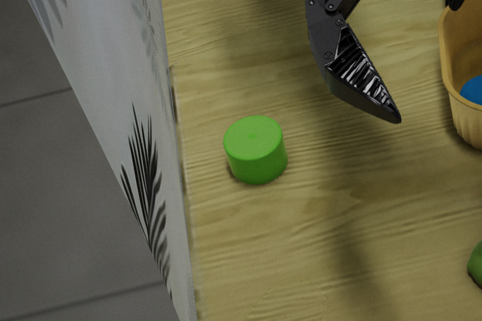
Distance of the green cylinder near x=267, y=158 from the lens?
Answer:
About 80.4 centimeters.
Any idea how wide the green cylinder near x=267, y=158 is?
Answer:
The green cylinder near x=267, y=158: about 5.4 centimeters.
